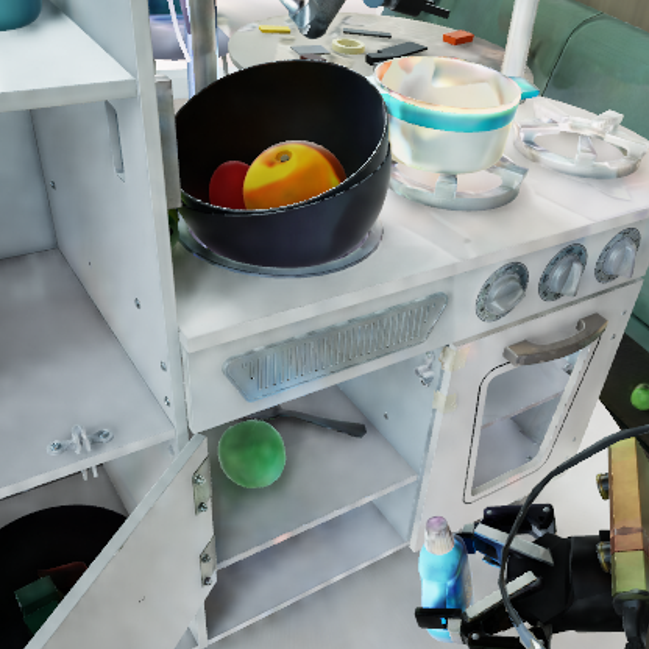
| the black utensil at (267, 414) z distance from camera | 80.3 cm |
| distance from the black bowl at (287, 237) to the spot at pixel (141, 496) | 34.7 cm |
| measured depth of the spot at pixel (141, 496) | 73.3 cm |
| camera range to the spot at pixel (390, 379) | 74.5 cm |
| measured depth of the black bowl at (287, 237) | 52.3 cm |
